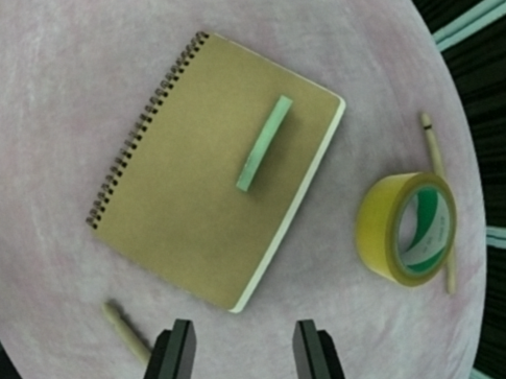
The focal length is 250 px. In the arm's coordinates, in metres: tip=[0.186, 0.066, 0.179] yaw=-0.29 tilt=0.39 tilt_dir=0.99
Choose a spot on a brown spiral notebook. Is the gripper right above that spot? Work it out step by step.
Brown spiral notebook: at (199, 242)
Going straight down, the gripper lands at: (230, 272)
Error right in the image ≈ -0.025 m
Error up in the image ≈ 0.025 m
Image right, in the arm's axes = (cos(yaw), sin(yaw)) = (cos(-0.29), sin(-0.29)) = (0.958, -0.286)
Image up, in the arm's axes = (-sin(yaw), cos(yaw)) = (0.286, 0.958)
Move = error right · image right + error up · image up = -0.025 · (0.958, -0.286) + 0.025 · (0.286, 0.958) = (-0.017, 0.031) m
Target = tip + move = (0.186, 0.066) + (-0.017, 0.031) = (0.169, 0.097) m
Length of the move = √((-0.017)² + 0.031²) = 0.035 m
Lined up (within 0.02 m)? 0.035 ≥ 0.02, so no
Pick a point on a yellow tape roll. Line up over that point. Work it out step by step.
Yellow tape roll: at (375, 208)
Going straight down, the gripper lands at: (230, 272)
Error right in the image ≈ 0.124 m
Error up in the image ≈ 0.050 m
Image right, in the arm's axes = (cos(yaw), sin(yaw)) = (cos(-0.29), sin(-0.29)) = (0.958, -0.286)
Image up, in the arm's axes = (-sin(yaw), cos(yaw)) = (0.286, 0.958)
Move = error right · image right + error up · image up = 0.124 · (0.958, -0.286) + 0.050 · (0.286, 0.958) = (0.133, 0.012) m
Target = tip + move = (0.186, 0.066) + (0.133, 0.012) = (0.319, 0.078) m
Length of the move = √(0.133² + 0.012²) = 0.134 m
Lined up before the move (within 0.02 m)? 0.134 ≥ 0.02, so no
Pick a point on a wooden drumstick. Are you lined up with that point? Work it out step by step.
Wooden drumstick: at (114, 316)
Going straight down, the gripper lands at: (230, 272)
Error right in the image ≈ -0.105 m
Error up in the image ≈ -0.049 m
Image right, in the arm's axes = (cos(yaw), sin(yaw)) = (cos(-0.29), sin(-0.29)) = (0.958, -0.286)
Image up, in the arm's axes = (-sin(yaw), cos(yaw)) = (0.286, 0.958)
Move = error right · image right + error up · image up = -0.105 · (0.958, -0.286) + (-0.049) · (0.286, 0.958) = (-0.115, -0.017) m
Target = tip + move = (0.186, 0.066) + (-0.115, -0.017) = (0.071, 0.049) m
Length of the move = √((-0.115)² + (-0.017)²) = 0.116 m
Lined up (within 0.02 m)? 0.116 ≥ 0.02, so no
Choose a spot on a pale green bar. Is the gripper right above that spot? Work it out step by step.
Pale green bar: at (260, 151)
Going straight down, the gripper lands at: (230, 272)
Error right in the image ≈ 0.020 m
Error up in the image ≈ 0.095 m
Image right, in the arm's axes = (cos(yaw), sin(yaw)) = (cos(-0.29), sin(-0.29)) = (0.958, -0.286)
Image up, in the arm's axes = (-sin(yaw), cos(yaw)) = (0.286, 0.958)
Move = error right · image right + error up · image up = 0.020 · (0.958, -0.286) + 0.095 · (0.286, 0.958) = (0.046, 0.085) m
Target = tip + move = (0.186, 0.066) + (0.046, 0.085) = (0.232, 0.151) m
Length of the move = √(0.046² + 0.085²) = 0.097 m
Lined up (within 0.02 m)? 0.097 ≥ 0.02, so no
